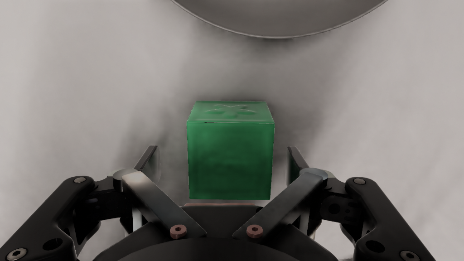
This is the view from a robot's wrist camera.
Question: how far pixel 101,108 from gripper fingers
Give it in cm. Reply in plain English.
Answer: From the end effector fingertips to pixel 101,108 it is 10.7 cm.

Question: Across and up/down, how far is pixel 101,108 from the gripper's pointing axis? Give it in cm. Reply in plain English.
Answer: In the end effector's frame, pointing the fingers straight at pixel 101,108 calls for a shift of 9.7 cm to the left and 2.0 cm up.

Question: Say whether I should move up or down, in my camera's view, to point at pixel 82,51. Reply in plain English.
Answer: To line up on pixel 82,51, the camera view shows the gripper should go up.

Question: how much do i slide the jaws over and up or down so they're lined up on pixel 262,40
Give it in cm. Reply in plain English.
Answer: The planar move that aligns the end effector with pixel 262,40 is 2.8 cm to the right and 7.1 cm up.

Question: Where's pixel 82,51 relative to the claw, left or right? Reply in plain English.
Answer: The side of the gripper that pixel 82,51 is on is the left.

